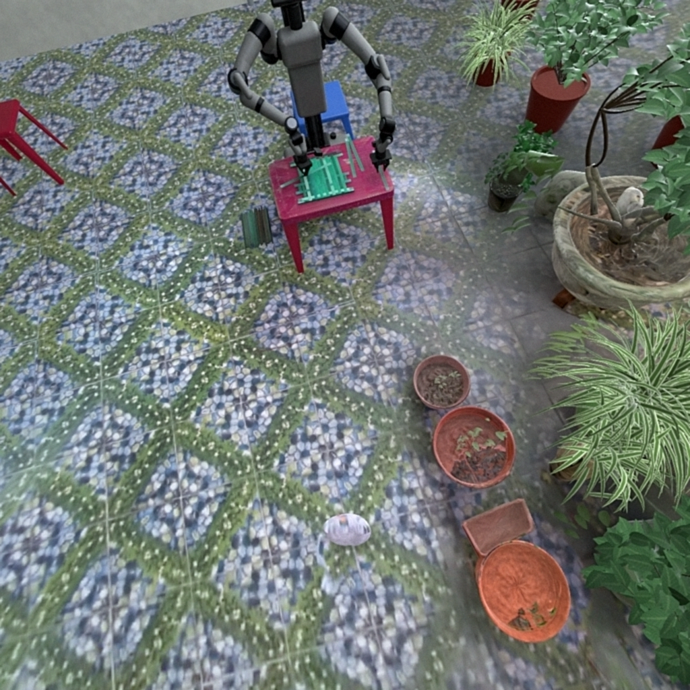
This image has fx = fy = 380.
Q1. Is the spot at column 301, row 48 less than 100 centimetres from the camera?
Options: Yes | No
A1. No

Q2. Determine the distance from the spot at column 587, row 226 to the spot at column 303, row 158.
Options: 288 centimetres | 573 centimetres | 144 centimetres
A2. 144 centimetres

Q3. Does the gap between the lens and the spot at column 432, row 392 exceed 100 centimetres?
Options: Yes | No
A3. Yes

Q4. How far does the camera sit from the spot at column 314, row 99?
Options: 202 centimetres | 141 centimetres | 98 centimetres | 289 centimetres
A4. 202 centimetres

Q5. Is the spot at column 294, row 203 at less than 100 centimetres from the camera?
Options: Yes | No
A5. No

